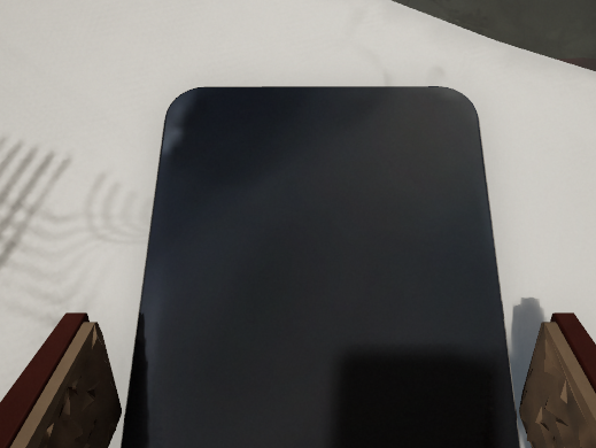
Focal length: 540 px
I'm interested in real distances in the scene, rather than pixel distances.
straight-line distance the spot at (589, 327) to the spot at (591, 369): 1.8 in
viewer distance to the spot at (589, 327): 4.5 in
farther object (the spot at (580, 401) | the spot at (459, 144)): the spot at (459, 144)
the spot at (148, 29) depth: 5.9 in
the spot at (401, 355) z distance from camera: 3.9 in
